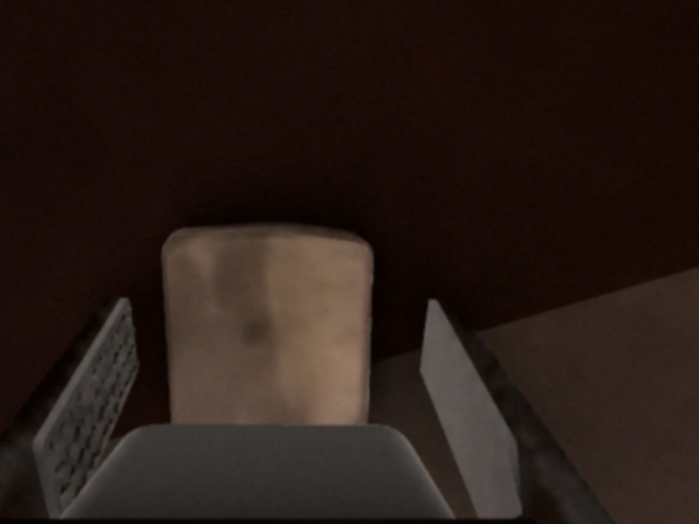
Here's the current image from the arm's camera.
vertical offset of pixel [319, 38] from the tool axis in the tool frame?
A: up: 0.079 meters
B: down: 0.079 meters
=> A
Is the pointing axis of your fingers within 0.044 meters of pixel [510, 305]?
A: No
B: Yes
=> A
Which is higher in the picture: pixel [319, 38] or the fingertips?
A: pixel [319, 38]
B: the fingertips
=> A
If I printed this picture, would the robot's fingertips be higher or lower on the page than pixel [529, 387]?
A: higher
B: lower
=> A
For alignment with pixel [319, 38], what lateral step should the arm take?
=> Right: 0.012 meters
